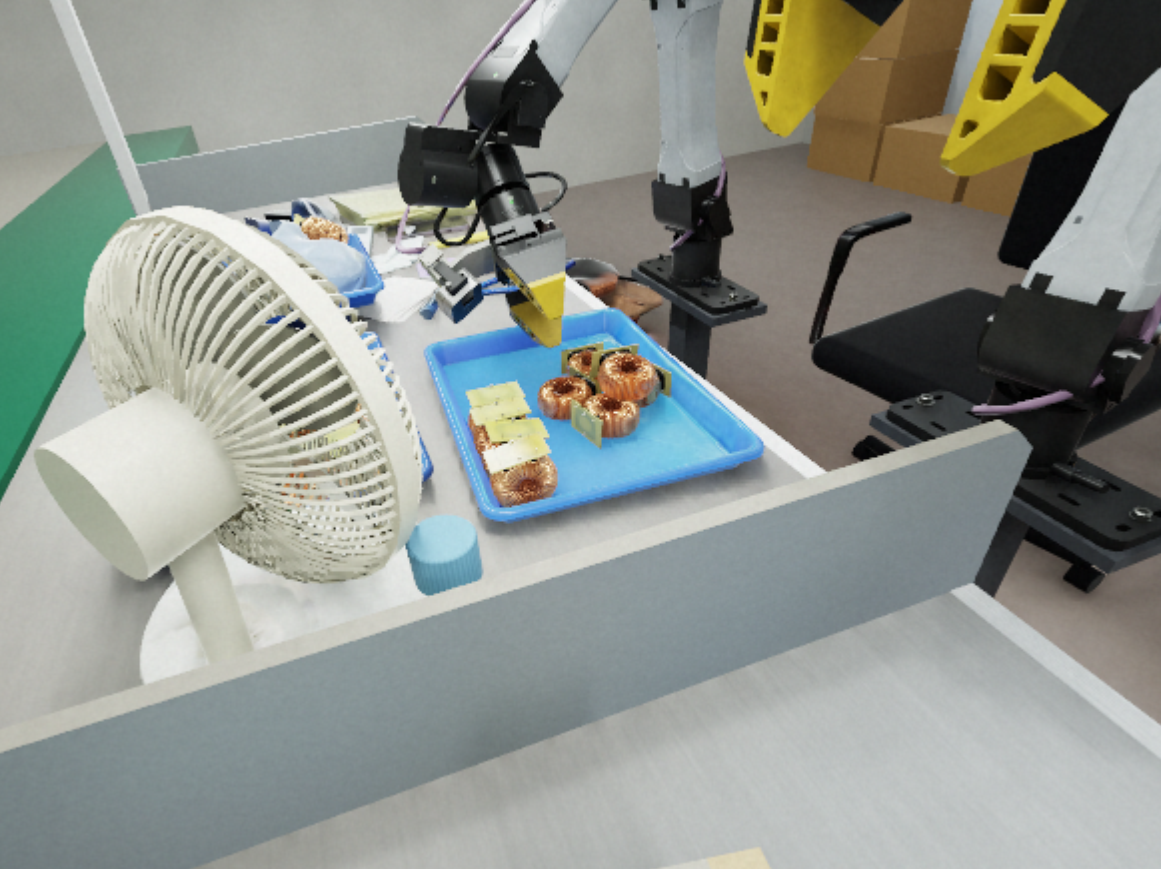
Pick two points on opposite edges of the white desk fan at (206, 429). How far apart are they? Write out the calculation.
True size ≈ 18.1 cm
Edges: (41, 481), (391, 372)
Size in pixels = √((391 - 41)² + (481 - 372)²) = 367 px
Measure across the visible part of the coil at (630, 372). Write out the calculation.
True size ≈ 5.5 cm
Edges: (597, 379), (655, 368)
Size in pixels = √((655 - 597)² + (379 - 368)²) = 59 px
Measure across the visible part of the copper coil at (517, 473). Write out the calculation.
True size ≈ 5.4 cm
Edges: (489, 484), (551, 461)
Size in pixels = √((551 - 489)² + (484 - 461)²) = 66 px
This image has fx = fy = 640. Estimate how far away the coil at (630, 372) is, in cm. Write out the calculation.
Distance = focal length · true size / size in pixels = 640 · 5.5 / 59 = 59.7 cm
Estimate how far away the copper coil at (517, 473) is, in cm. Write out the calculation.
Distance = focal length · true size / size in pixels = 640 · 5.4 / 66 = 52.4 cm
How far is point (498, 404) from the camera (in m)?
0.577
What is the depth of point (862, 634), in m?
0.412
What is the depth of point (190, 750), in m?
0.289
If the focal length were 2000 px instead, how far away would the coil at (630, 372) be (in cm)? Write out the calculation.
Distance = focal length · true size / size in pixels = 2000 · 5.5 / 59 = 186.4 cm
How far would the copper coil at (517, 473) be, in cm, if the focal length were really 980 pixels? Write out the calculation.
Distance = focal length · true size / size in pixels = 980 · 5.4 / 66 = 80.2 cm
